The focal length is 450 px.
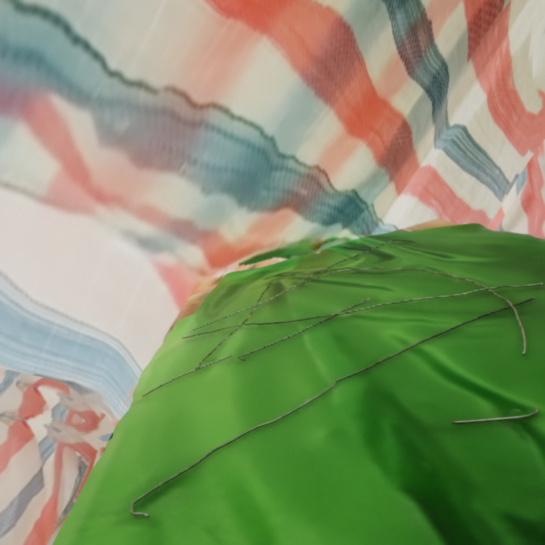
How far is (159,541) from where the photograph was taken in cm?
21.8

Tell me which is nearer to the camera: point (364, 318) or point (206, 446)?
point (206, 446)

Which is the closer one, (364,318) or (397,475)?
(397,475)

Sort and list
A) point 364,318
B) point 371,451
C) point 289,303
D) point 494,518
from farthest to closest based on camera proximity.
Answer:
point 289,303 > point 364,318 > point 371,451 > point 494,518

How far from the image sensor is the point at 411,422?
0.25m

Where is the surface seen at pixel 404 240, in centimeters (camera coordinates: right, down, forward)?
(18.1, -4.4, 60.8)

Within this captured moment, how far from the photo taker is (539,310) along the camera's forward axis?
12.90 inches

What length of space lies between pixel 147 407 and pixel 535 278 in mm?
345

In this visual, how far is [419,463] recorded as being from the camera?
0.22 m

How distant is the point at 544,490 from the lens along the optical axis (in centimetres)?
18.9

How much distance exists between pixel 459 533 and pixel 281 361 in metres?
0.21

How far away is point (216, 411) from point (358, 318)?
0.16 m

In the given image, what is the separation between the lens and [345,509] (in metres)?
0.21

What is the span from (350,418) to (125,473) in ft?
0.47

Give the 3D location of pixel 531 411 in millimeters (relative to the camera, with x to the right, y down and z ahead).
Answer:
(135, 72, 233)

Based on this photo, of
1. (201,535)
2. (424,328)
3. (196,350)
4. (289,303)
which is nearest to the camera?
(201,535)

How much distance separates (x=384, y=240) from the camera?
0.66 meters

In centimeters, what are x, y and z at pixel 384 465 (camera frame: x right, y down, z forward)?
(5.8, 9.9, 22.8)

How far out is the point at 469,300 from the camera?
37.9cm

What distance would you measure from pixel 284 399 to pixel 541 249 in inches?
11.80

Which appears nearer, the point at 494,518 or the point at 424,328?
the point at 494,518

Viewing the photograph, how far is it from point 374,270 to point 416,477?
0.34m

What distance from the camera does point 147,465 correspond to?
28.2 cm
